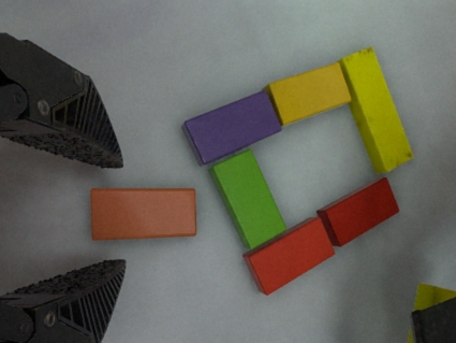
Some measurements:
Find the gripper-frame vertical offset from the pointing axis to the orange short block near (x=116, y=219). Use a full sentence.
Relative to where the jaws point in the wrist view, the orange short block near (x=116, y=219) is 0.3 cm down.
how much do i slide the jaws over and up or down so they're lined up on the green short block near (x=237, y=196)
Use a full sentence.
The horizontal and vertical correction to target the green short block near (x=237, y=196) is 5.5 cm to the right and 1.1 cm up.
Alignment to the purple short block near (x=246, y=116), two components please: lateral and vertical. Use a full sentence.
To point right at the purple short block near (x=246, y=116), I need to shift 6.0 cm to the right and 6.4 cm up.
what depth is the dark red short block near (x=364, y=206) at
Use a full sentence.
From the look of it, the dark red short block near (x=364, y=206) is 28.5 cm from the camera.
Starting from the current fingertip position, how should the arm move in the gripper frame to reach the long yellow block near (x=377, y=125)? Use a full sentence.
The hand-frame displacement from the fingertips to the long yellow block near (x=377, y=125) is 15.4 cm to the right, 6.7 cm up and 10.5 cm forward.
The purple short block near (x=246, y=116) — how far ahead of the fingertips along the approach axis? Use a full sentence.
The purple short block near (x=246, y=116) lies ahead of the gripper tips, along the gripper axis, by 5.8 cm.
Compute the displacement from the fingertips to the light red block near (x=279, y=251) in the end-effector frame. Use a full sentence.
In gripper coordinates, the offset from the fingertips to the light red block near (x=279, y=251) is 8.2 cm to the right, 2.5 cm down and 6.8 cm forward.
